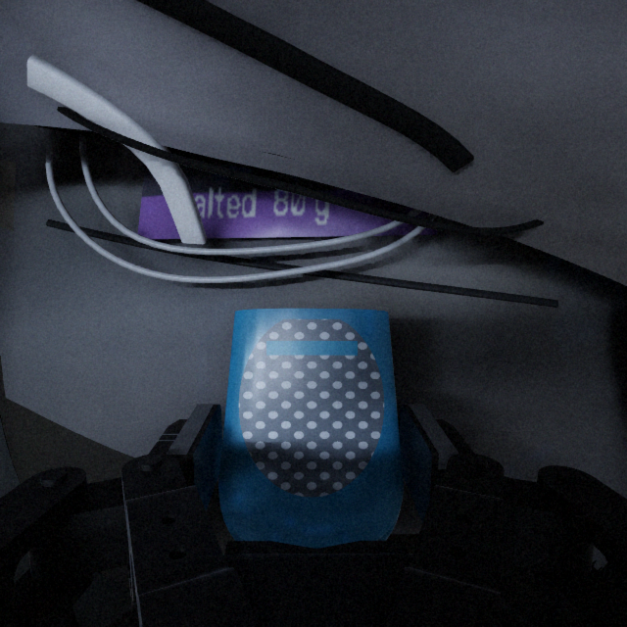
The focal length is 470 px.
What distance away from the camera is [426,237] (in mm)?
199

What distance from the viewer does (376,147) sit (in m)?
0.131

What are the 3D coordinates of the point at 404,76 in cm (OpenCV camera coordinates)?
(2.2, -5.6, 11.2)

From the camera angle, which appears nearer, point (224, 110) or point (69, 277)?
point (224, 110)

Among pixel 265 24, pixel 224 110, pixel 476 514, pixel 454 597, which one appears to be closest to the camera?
pixel 454 597

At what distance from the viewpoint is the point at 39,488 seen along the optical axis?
9.5 cm

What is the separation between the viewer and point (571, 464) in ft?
0.606

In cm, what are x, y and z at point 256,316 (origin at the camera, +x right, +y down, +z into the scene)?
(-1.7, 0.1, 13.7)

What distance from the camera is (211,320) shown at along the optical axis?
184 millimetres

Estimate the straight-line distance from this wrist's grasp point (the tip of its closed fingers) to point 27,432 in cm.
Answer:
11.4

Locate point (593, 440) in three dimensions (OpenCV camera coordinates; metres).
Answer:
(0.112, 0.051, 0.188)

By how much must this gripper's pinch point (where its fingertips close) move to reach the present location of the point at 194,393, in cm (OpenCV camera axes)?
(-4.4, -0.9, 2.7)

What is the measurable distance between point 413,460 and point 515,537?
1.41 inches

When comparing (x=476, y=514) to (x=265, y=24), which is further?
(x=265, y=24)

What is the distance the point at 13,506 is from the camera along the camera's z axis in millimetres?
89

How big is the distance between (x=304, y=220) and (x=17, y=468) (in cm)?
14.6

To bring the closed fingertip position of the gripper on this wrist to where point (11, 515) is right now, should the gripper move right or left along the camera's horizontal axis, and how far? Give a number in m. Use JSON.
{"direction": "left", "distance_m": 0.055}

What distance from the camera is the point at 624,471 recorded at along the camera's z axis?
0.626 ft

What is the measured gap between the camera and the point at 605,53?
98mm

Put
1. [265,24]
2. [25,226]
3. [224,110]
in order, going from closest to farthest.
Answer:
[265,24] → [224,110] → [25,226]

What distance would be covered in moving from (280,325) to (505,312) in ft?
0.347

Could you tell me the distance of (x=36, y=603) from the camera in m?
0.090

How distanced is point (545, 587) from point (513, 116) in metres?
0.107

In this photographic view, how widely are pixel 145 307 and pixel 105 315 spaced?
0.055ft

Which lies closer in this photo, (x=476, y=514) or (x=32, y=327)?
(x=476, y=514)

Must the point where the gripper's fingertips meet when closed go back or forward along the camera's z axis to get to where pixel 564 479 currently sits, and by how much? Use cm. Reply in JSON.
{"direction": "back", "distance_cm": 5.0}

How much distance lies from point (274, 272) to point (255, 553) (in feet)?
0.350
